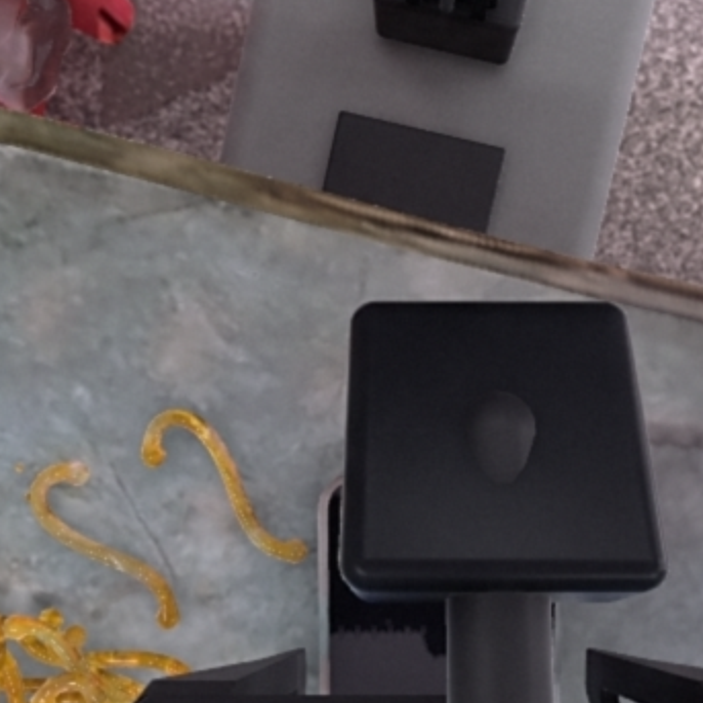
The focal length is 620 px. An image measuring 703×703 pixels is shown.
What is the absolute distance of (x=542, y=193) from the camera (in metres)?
0.712

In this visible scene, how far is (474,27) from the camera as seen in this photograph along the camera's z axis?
649mm

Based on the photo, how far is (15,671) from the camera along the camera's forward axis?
0.211 metres

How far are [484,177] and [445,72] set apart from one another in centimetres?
13.0

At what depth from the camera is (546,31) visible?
711 millimetres

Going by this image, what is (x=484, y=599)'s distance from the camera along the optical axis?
0.075 meters

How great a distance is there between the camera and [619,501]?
0.074m

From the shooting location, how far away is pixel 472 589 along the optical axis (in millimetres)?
74

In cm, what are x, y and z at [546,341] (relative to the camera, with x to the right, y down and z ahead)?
(2.9, -0.2, 8.5)

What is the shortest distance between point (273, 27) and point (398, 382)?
0.766 metres

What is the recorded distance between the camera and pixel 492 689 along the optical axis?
0.237 feet

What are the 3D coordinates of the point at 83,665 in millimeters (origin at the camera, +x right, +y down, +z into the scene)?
(-82, 98, 201)

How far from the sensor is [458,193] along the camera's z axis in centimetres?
71.5

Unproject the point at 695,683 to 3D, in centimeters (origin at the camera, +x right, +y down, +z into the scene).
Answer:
(7.3, 6.9, 11.9)
